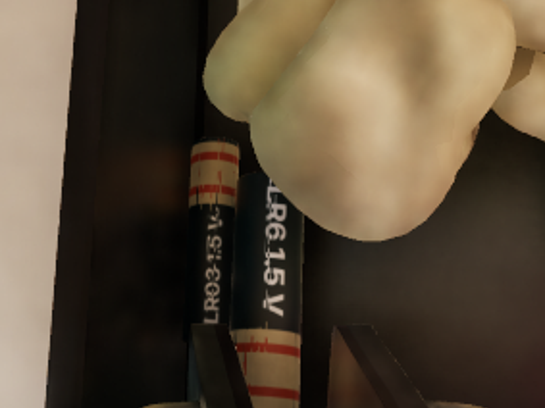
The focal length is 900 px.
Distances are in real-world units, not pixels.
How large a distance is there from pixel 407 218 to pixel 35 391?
0.091 metres

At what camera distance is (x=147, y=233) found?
169 mm

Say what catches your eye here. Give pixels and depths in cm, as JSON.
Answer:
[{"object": "battery", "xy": [212, 243], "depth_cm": 18.3}]

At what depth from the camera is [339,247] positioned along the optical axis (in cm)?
19.2

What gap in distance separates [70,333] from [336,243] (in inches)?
2.75

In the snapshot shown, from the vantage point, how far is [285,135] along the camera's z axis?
0.145 metres

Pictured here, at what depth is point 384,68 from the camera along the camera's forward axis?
0.143 metres

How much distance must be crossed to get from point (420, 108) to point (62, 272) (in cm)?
6.2

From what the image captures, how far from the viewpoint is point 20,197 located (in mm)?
202

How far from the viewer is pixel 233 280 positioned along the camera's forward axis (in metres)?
0.181

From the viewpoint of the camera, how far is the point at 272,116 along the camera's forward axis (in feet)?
0.483

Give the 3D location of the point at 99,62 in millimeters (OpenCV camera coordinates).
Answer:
(-30, -25, 154)

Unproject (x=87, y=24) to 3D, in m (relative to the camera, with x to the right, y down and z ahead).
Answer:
(-0.033, -0.032, 0.156)

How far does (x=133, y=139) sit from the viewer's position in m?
0.165

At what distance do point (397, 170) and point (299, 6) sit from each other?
32mm
